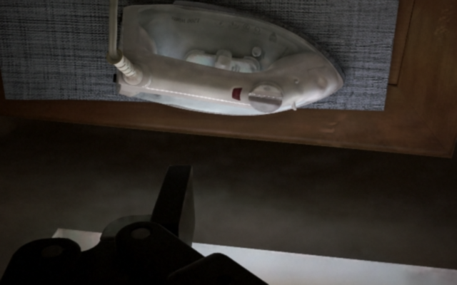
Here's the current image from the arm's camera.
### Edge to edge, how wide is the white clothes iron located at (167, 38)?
0.114 m

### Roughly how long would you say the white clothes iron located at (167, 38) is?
0.240 m

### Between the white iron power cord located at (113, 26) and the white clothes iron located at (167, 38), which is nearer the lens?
the white iron power cord

